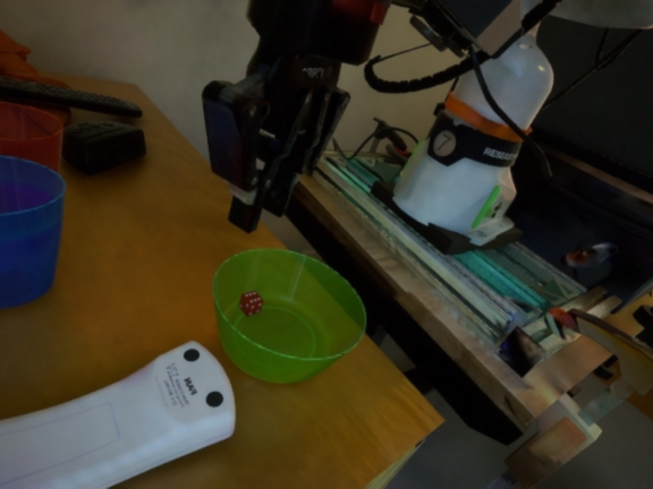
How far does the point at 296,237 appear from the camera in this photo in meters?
1.451

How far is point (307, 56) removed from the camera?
203mm

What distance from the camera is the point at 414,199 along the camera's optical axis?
543mm

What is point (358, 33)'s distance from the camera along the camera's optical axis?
19.3 centimetres

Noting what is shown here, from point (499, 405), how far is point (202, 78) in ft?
2.892

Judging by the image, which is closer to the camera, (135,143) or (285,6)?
(285,6)

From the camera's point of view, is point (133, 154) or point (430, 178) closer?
point (133, 154)

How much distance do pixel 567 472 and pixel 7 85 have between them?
1737 millimetres

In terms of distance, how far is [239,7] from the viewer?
0.832m

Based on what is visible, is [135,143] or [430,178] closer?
[135,143]

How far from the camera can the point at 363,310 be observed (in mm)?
297

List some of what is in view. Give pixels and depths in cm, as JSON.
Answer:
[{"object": "green bowl", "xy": [288, 328], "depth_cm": 31.7}, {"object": "black remote control", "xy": [61, 99], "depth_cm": 47.1}]

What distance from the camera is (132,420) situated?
191 mm

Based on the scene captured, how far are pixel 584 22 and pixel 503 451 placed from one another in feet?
4.220

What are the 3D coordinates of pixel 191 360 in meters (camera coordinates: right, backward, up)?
(-0.082, -0.221, -0.070)

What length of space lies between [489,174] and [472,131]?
0.211ft

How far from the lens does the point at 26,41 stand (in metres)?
0.645

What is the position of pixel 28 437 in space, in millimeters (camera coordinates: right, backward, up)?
(-140, -169, -91)
